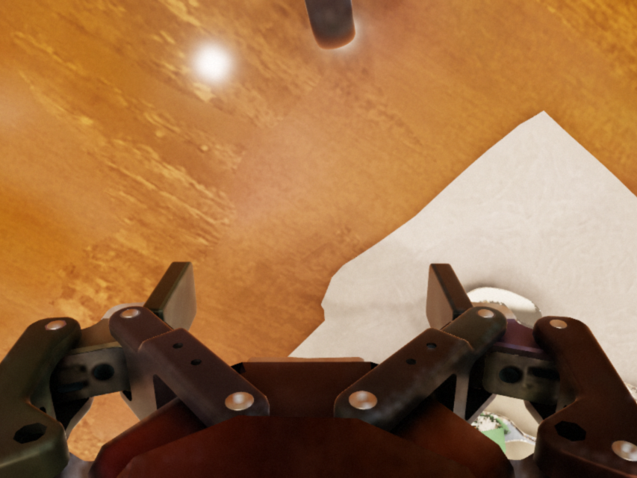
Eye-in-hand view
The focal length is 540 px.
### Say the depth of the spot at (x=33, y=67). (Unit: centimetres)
27.2 centimetres

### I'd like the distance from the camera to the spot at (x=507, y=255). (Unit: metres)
0.307 metres

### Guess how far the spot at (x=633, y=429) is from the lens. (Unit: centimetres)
10.7 centimetres

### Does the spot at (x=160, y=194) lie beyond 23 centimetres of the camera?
yep

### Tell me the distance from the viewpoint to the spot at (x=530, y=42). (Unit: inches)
10.5 inches

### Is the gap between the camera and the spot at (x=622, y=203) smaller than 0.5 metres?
yep

